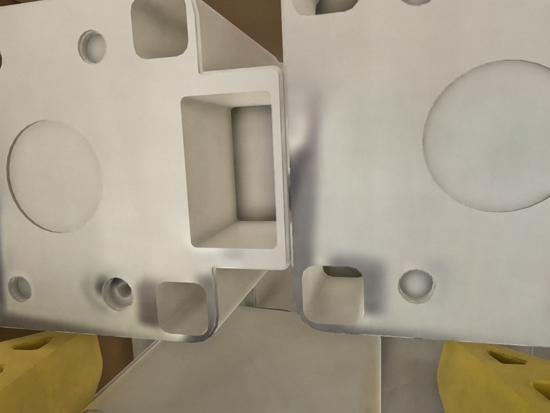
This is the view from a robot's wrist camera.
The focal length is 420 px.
Input: Roughly how far is the spot at 419,299 from the spot at 137,314 in the actual scene? Give it in mm. Don't use digits.
Output: Forty-nine millimetres
Input: Looking at this photo, what's the depth of the spot at 497,137? Give it in mm. Don't use digits.
Output: Fifty-eight millimetres
Input: Estimate the distance that separates the spot at 497,137 and the spot at 305,73. Give it in mm. Don't use digits.
Output: Twenty-nine millimetres
Input: what depth is the spot at 113,238 at
Give it in mm. Don't use digits.
Output: Seventy-five millimetres
Input: Now determine: the spot at 419,299 or the spot at 253,56, which is farther from the camera?
Output: The spot at 253,56
Input: please estimate depth for the spot at 290,234
Give it in mm. Don't use digits.
Output: Sixty-eight millimetres
